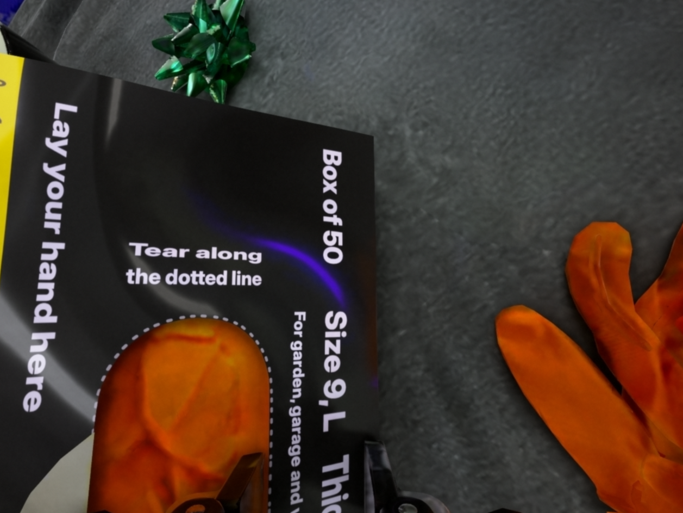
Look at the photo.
- farther from lens, the green bow at (x=208, y=42) or the point at (x=28, y=21): The point at (x=28, y=21).
- lens-to-point at (x=311, y=339) distance: 11.6 cm.
- measured depth of the point at (x=253, y=33): 21.6 cm.
